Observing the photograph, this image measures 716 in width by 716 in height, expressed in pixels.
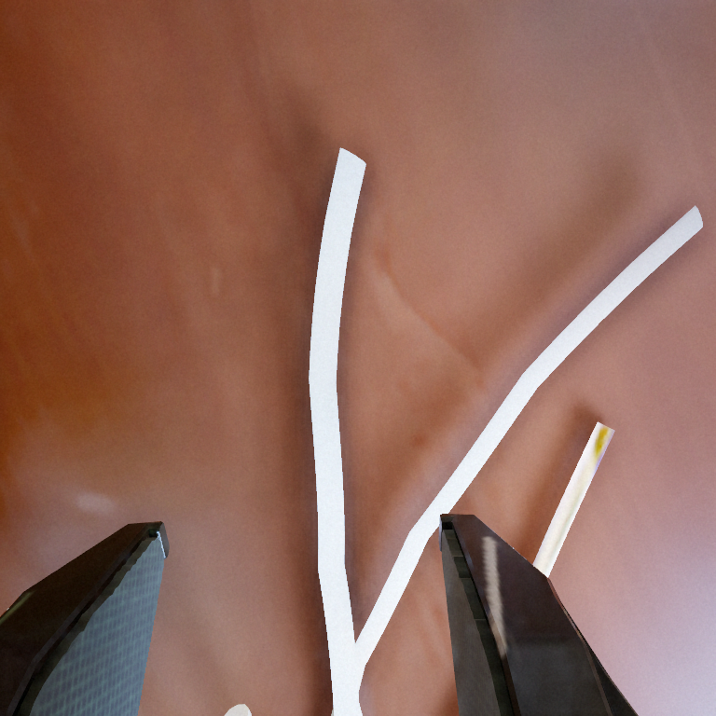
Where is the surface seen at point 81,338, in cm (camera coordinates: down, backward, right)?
(-0.4, -11.7, -5.4)

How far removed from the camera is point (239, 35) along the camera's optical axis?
4.41 inches

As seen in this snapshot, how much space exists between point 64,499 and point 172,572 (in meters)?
0.026

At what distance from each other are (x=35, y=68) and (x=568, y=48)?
10.0 centimetres

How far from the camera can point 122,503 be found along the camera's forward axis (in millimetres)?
120

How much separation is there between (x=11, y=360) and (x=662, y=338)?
0.128m

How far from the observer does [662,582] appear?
0.399 feet

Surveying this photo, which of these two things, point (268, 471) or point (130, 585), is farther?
point (268, 471)

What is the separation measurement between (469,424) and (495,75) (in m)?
0.067

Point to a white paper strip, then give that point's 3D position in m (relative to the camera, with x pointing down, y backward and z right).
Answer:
[327, 421], at (0.012, -0.111, -0.006)

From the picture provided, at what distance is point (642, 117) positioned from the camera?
0.113 metres

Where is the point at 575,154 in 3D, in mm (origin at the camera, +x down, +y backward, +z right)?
(-39, -114, 41)

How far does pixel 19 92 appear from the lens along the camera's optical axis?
11.3 centimetres

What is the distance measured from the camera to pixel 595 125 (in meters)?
0.113

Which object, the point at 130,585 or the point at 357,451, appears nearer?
the point at 130,585

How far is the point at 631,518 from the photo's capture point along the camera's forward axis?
0.120m

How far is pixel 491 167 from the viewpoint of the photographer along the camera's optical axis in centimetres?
11.4
